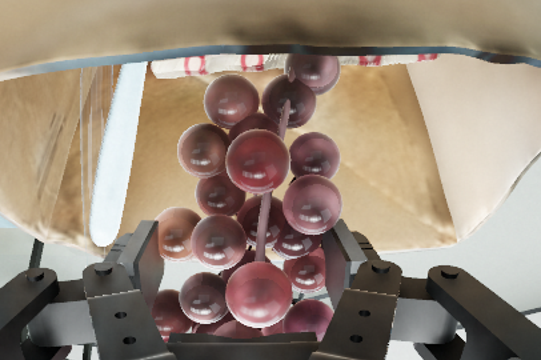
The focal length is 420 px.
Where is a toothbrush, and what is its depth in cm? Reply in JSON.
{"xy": [104, 212], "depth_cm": 18.9}
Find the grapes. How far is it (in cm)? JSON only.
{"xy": [259, 284], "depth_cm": 11.2}
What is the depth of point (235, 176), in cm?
12.5
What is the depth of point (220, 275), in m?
0.151
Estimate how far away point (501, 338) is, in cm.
7.1
